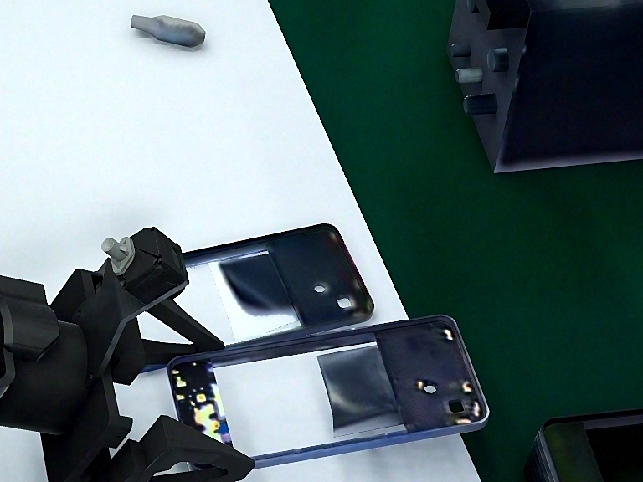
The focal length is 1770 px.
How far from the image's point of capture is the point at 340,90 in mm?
1203

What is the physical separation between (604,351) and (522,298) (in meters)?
0.061

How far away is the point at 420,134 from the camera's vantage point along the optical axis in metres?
1.182

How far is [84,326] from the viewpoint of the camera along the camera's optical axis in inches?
34.80

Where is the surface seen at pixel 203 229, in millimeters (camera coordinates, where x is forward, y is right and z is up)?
(1100, -73, 7)

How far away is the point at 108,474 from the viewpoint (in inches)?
34.84

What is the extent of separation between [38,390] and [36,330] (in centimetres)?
2.9

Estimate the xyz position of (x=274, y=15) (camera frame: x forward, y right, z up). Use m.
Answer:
(1.249, -0.033, 0.159)

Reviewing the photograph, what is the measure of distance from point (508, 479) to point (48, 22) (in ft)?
1.515

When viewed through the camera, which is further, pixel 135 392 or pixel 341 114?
pixel 341 114

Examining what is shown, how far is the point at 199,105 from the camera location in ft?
3.852

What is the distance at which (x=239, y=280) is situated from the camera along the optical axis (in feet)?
3.522

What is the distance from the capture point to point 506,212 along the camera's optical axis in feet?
3.743

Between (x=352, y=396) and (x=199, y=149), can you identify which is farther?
(x=199, y=149)

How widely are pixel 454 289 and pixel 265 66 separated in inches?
8.74

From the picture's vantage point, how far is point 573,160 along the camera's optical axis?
1171 mm

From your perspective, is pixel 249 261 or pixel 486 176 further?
pixel 486 176

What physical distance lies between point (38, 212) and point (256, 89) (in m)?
0.181

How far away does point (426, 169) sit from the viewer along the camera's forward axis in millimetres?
1161

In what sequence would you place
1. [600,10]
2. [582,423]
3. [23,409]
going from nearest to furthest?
[23,409] → [582,423] → [600,10]

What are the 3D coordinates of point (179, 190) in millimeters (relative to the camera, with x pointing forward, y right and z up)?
(1121, -90, 32)

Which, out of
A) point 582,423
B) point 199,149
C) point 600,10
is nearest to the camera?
point 582,423

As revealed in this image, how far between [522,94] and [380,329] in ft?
0.683
